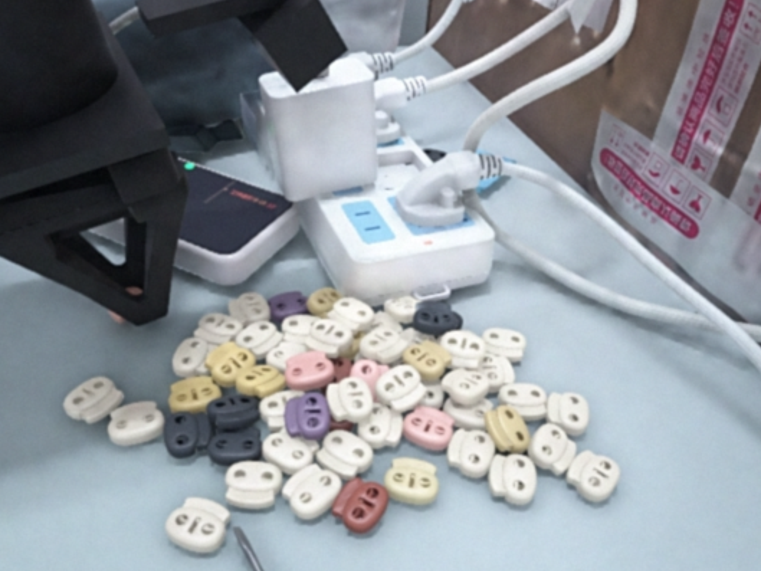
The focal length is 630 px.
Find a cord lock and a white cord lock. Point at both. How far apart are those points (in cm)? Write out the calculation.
Cord lock: pixel (295, 460), depth ≈ 22.5 cm
White cord lock: pixel (347, 455), depth ≈ 22.9 cm
Gap in the image plane ≈ 1.8 cm
Depth gap = 22.9 - 22.5 = 0.4 cm
Straight-line distance = √(gap in the image plane² + depth gap²) = √(1.8² + 0.4²) = 1.8 cm
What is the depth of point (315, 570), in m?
0.204
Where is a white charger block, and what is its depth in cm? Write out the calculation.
Location: (312, 157)
Edge pixels: (269, 138), (375, 120)
Size in the image = √((375 - 269)² + (138 - 120)²) = 108 px
True size ≈ 5.0 cm
Distance from the camera = focal length × true size / size in the image = 630 × 5.0 / 108 = 29.2 cm
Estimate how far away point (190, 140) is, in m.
0.367
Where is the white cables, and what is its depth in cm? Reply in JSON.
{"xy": [591, 62], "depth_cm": 26.0}
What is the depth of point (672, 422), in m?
0.261
